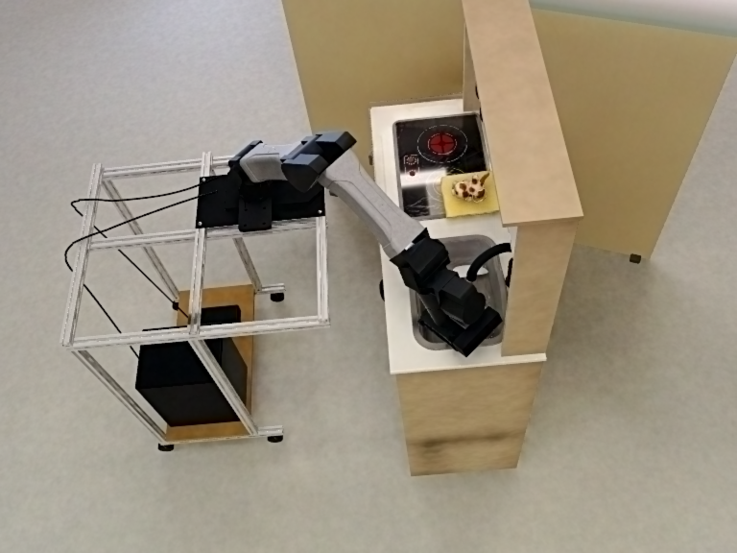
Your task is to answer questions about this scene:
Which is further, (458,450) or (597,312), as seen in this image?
(597,312)

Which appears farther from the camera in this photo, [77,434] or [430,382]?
[77,434]

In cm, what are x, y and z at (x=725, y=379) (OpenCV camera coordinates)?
(95.6, 27.7, 198.0)

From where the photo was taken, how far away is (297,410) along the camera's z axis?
2047 mm

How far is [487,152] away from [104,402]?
1.302 metres

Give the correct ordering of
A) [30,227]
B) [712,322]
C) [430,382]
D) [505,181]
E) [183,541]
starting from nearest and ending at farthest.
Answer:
[505,181] → [430,382] → [183,541] → [712,322] → [30,227]

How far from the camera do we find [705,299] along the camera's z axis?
211.0 centimetres

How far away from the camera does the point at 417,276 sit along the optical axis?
1.198 m

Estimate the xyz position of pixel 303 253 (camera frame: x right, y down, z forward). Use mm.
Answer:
(-204, -71, 2321)

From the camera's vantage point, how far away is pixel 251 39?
2873 millimetres

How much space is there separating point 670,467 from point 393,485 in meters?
0.703

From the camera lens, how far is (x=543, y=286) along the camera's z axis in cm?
113.0

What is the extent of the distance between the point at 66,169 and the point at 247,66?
0.759 m

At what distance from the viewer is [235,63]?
2809 millimetres

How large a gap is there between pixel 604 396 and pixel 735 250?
0.635 metres

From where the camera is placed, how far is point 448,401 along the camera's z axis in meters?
1.501

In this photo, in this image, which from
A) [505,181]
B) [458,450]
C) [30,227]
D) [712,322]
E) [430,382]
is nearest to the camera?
[505,181]

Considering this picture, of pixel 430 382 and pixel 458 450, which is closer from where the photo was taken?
pixel 430 382

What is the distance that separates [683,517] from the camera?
1806 millimetres

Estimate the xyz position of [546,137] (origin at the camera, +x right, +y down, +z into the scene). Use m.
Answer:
(0.249, -0.194, 1.035)

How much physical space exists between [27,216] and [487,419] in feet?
5.775

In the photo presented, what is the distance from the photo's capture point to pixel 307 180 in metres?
1.214

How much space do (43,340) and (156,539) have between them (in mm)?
739
